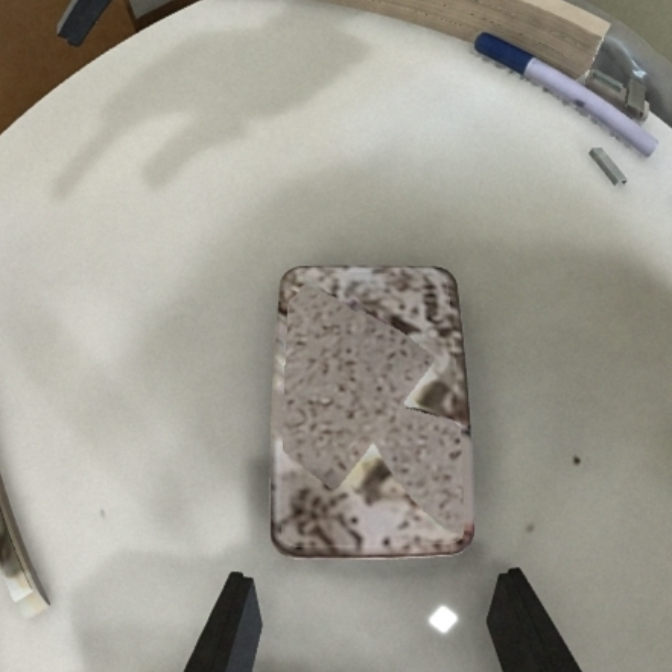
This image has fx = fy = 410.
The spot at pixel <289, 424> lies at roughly 12 centimetres from the camera.
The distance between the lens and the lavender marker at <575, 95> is 20 centimetres.
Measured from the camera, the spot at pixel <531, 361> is 14 centimetres away.
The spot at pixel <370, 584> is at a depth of 12 centimetres.
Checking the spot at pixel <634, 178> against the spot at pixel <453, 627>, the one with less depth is the spot at pixel <453, 627>.
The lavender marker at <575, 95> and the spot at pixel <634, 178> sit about 6 centimetres from each other.
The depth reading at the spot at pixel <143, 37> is 26 centimetres.
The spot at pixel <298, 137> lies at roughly 19 centimetres from the camera.
